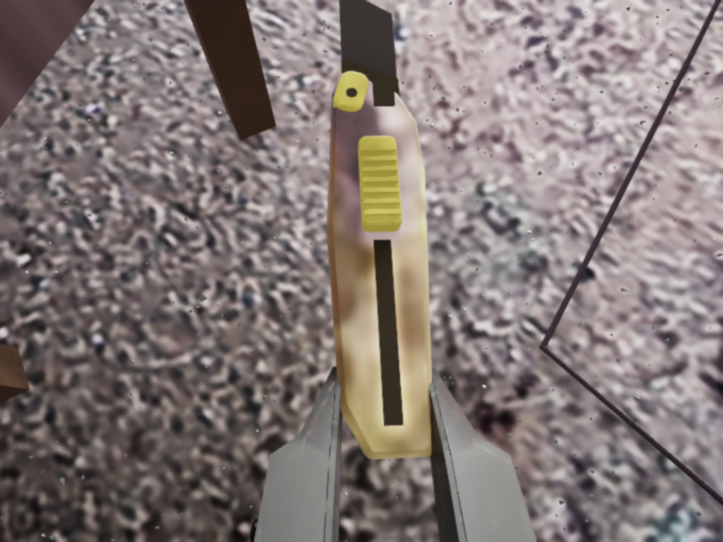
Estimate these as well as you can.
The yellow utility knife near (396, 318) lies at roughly 12.2 centimeters from the camera.
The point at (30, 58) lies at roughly 13.0 centimeters from the camera.
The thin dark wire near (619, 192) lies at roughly 35.5 centimeters from the camera.
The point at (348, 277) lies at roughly 12.5 centimeters from the camera.
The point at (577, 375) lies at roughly 31.5 centimeters from the camera.
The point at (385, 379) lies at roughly 11.7 centimeters from the camera.
